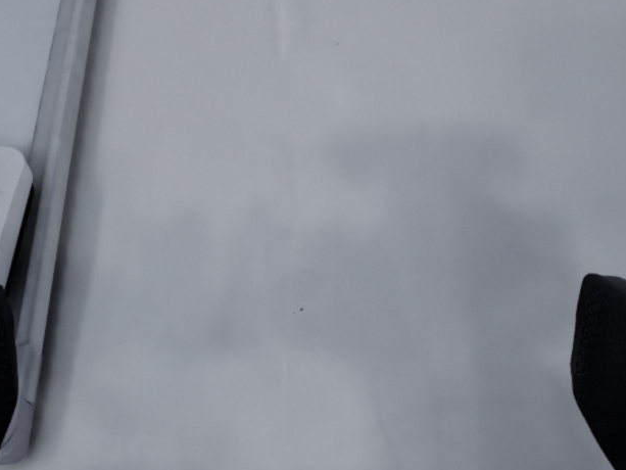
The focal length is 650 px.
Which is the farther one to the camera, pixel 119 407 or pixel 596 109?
pixel 596 109

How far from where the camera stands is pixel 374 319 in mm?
316

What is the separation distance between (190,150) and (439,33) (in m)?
0.176

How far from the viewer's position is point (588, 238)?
0.340 m

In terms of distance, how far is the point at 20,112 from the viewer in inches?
14.07

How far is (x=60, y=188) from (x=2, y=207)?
0.042 m

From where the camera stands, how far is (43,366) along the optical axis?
0.302 metres

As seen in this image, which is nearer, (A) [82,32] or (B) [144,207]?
(B) [144,207]

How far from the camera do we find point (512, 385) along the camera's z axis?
0.301 meters

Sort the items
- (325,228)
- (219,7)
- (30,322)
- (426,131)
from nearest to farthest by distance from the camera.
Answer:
(30,322), (325,228), (426,131), (219,7)

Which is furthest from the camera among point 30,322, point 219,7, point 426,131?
point 219,7

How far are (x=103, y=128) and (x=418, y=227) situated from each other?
0.186 m

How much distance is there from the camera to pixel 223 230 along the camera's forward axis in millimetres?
339

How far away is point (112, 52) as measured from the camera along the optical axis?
0.400 meters

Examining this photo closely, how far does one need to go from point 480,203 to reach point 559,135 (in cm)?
6.9

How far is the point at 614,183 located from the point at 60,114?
30.3 centimetres

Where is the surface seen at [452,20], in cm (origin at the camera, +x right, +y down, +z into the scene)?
(9.0, -13.7, 41.8)

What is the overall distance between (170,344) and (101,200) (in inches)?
3.63

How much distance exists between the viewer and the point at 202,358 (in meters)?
0.305

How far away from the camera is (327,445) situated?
286 millimetres

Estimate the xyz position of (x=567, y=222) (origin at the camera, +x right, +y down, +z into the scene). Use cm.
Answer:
(13.4, -0.7, 34.5)

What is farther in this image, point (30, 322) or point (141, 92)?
point (141, 92)

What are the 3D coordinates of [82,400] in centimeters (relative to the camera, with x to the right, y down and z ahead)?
(-10.4, 7.5, 29.4)
